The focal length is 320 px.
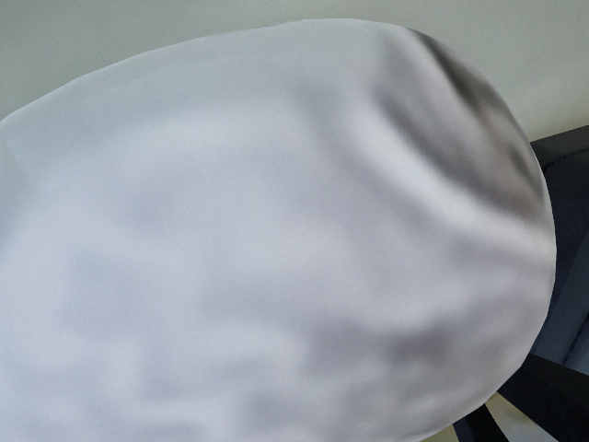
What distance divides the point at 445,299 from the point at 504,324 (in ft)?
0.04

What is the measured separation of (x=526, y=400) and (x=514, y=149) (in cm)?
5.5

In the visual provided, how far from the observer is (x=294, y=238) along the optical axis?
0.03 m

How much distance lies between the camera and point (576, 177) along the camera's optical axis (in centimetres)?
8.9

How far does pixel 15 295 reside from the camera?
3.0cm

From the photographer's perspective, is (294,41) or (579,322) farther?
(579,322)

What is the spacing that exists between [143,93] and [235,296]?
0.02 m

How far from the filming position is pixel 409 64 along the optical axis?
1.55 inches

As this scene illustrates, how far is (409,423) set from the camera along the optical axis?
44 mm

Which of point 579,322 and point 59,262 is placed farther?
point 579,322

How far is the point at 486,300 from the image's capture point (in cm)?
3.9

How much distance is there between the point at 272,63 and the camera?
0.03 meters

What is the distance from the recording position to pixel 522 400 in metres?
0.07

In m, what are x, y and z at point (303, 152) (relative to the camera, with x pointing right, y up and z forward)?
(0.001, 0.007, 0.032)

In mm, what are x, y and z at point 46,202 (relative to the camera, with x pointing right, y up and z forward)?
(-22, 2, 29)

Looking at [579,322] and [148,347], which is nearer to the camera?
[148,347]

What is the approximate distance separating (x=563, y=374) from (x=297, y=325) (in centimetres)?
6.7

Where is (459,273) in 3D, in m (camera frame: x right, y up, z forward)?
(0.019, -0.006, 0.037)

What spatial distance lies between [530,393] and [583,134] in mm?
86

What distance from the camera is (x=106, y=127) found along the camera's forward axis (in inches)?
1.15
